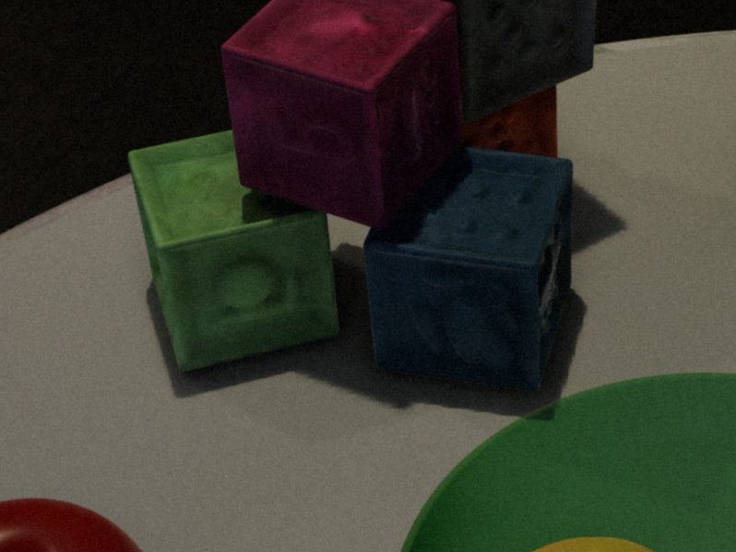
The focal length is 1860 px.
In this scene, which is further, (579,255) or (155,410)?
(579,255)

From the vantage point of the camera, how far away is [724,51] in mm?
731

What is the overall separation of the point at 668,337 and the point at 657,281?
0.091 feet

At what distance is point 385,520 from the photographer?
55.8cm

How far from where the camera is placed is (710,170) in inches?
26.54

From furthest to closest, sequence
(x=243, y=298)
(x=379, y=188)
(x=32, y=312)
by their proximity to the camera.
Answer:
(x=32, y=312) > (x=243, y=298) > (x=379, y=188)

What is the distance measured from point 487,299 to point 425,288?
0.02 meters

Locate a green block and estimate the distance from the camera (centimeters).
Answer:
(194, 211), 59.5 centimeters

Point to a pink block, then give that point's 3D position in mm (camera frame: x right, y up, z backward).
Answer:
(317, 57), at (-15, 66, -559)

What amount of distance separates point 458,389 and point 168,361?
0.320 ft

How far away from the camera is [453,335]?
588 mm

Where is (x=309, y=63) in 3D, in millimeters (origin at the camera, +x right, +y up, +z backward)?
(-18, 64, -558)

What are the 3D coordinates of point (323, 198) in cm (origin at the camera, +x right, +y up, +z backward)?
(-1.4, 2.4, -58.0)

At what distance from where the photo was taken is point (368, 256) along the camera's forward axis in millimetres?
573

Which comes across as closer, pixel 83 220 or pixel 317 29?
pixel 317 29

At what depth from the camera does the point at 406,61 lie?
0.56 meters

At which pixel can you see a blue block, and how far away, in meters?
[496,269], 0.567 meters

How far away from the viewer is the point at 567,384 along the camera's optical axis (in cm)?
59.6

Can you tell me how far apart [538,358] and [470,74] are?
9.4cm

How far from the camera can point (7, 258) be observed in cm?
66.4
